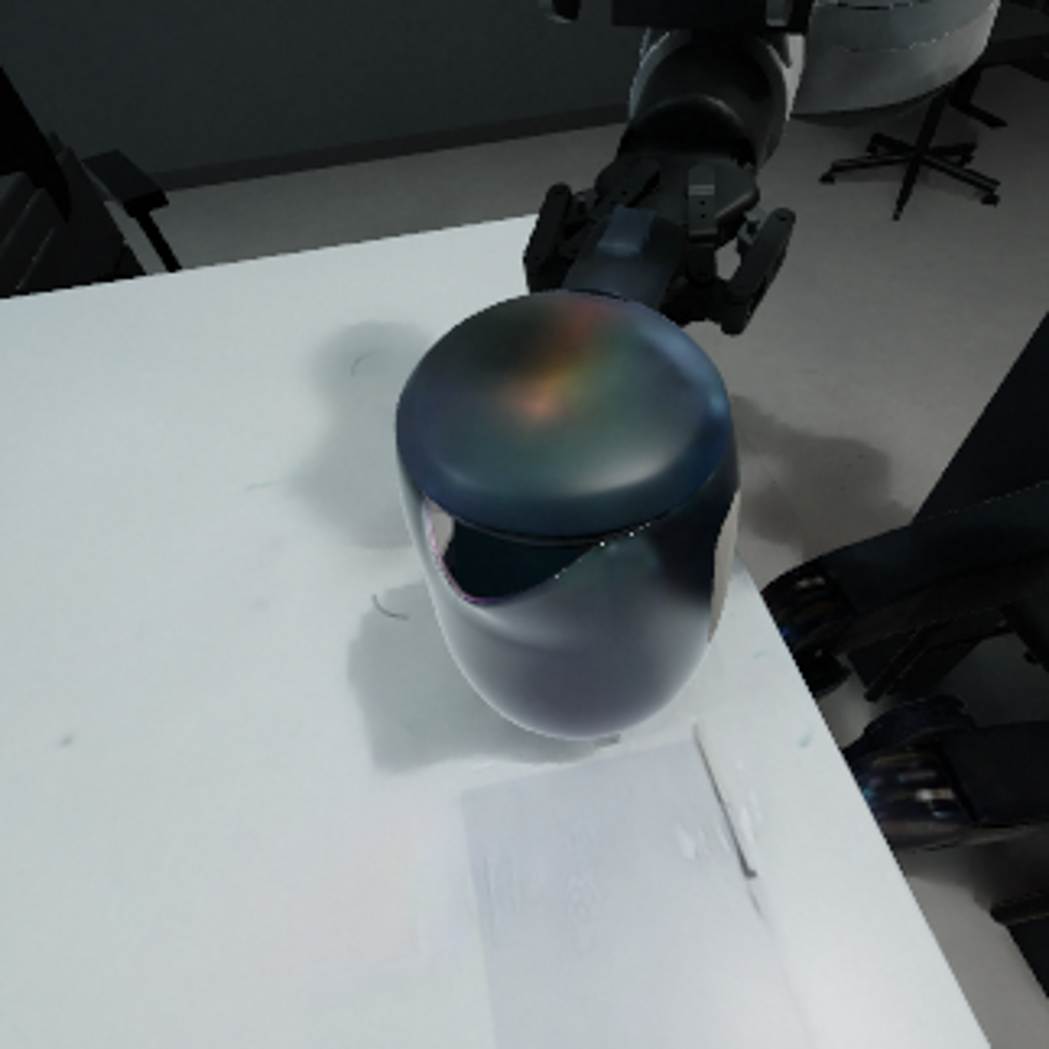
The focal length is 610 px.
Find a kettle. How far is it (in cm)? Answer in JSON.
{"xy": [612, 443], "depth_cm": 18.6}
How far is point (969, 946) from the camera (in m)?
0.934
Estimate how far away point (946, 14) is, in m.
0.312
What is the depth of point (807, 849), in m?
0.339
